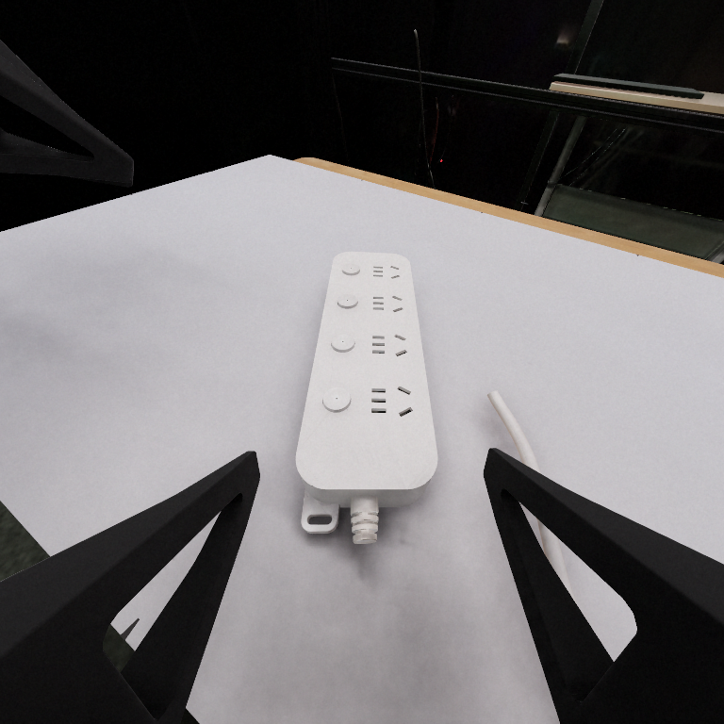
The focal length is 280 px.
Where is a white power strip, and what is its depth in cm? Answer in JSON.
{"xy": [383, 436], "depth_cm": 13.9}
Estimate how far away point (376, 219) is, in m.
0.37
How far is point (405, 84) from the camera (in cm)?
100.1
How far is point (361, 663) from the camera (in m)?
0.11
